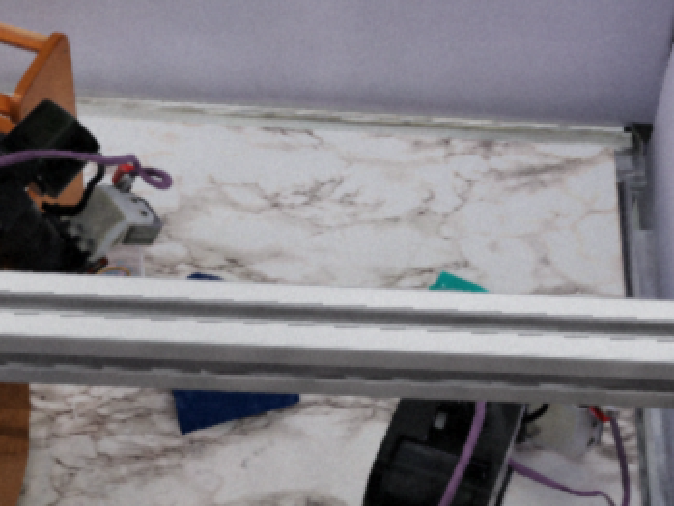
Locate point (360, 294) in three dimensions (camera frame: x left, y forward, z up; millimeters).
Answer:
(-8, 650, -15)

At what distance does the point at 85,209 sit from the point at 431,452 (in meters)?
0.466

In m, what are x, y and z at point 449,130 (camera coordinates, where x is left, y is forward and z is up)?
(-0.131, 2.087, 0.143)

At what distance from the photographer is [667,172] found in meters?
1.995

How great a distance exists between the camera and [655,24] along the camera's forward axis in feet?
6.455

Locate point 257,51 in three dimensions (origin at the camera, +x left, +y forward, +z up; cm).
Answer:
(8.8, 202.6, 22.7)

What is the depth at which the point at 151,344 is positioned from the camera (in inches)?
25.01

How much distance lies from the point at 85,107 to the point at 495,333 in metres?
1.499

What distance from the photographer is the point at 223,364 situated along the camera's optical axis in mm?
655

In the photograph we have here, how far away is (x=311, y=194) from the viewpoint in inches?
78.62

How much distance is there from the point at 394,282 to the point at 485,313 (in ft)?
4.183

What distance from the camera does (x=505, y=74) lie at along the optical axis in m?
2.038

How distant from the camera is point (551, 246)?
1.963 m

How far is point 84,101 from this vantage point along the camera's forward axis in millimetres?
2095

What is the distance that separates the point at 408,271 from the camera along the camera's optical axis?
1933mm

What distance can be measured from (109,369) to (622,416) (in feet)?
4.069

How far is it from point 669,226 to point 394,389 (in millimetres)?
1366
